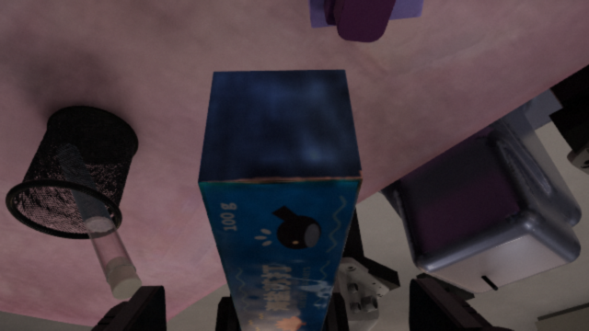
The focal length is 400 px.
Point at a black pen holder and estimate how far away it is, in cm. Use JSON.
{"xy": [79, 126], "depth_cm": 36.0}
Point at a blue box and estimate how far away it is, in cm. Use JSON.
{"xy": [288, 119], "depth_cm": 13.5}
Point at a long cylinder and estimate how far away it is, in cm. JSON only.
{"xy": [98, 216], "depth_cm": 31.9}
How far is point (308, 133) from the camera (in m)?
0.131
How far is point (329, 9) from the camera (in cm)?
21.7
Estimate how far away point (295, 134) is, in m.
0.130
